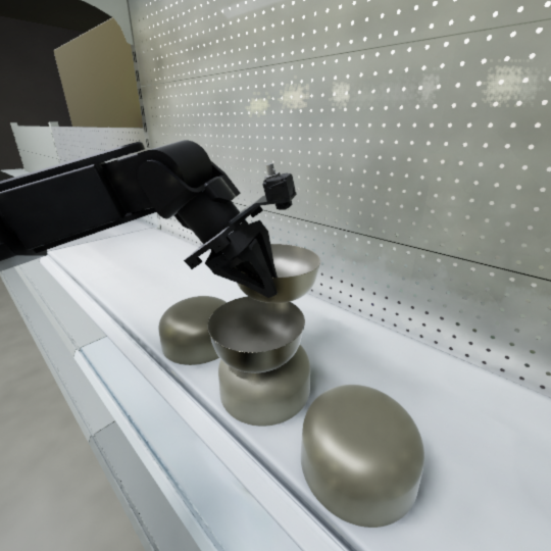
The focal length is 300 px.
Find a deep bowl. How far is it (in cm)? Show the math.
Position in the image: (380, 459)
Opposite edges: (301, 456), (424, 456)
Size in the image = 424 − 301 = 123 px
True size ≈ 12.1 cm
Distance from the camera = focal length × true size / size in the image = 300 × 12.1 / 123 = 29.5 cm
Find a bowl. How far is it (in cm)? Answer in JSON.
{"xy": [300, 280], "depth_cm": 37.9}
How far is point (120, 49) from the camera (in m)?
1.17
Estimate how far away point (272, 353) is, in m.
0.34
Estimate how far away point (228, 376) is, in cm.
38.4
